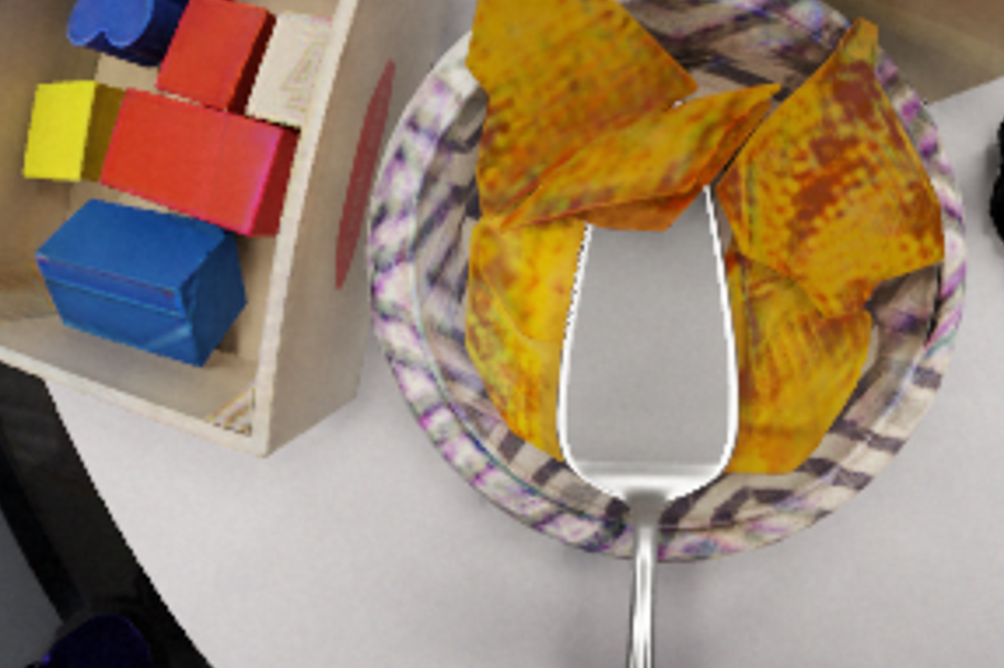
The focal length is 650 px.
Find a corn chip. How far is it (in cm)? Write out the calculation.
Position in the image: (624, 159)
Edges: (500, 233), (745, 118)
Apparent span = sqrt((745 - 500)^2 + (233 - 118)^2) = 271 px
Real span ≈ 6.6 cm
Distance = focal length * real span / apparent span = 650 * 6.6 / 271 = 15.8 cm
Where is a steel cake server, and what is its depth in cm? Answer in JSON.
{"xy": [624, 379], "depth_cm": 16.2}
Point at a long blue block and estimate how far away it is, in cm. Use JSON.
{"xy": [152, 299], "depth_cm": 14.2}
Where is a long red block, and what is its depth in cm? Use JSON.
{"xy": [236, 155], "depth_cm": 14.3}
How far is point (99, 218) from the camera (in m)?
0.149
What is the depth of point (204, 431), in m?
0.129
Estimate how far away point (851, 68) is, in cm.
12.9
